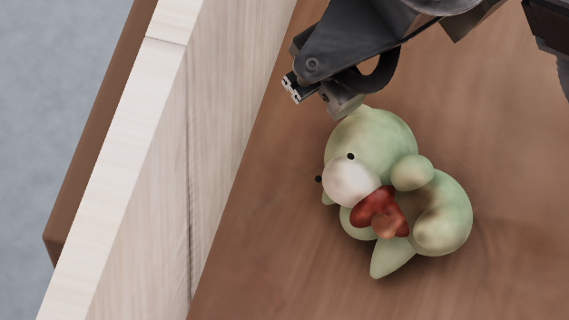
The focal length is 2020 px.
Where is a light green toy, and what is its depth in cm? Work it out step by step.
Pixel: (362, 179)
Edge pixels: (343, 119), (433, 256)
Apparent span = √((433 − 343)² + (256 − 119)²) = 164 px
Actual span ≈ 6.3 cm
Depth = focal length × actual span ÷ apparent span = 2020 × 6.3 ÷ 164 = 77.6 cm
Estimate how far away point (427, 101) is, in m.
0.814
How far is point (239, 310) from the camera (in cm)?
77.5
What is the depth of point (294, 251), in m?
0.785
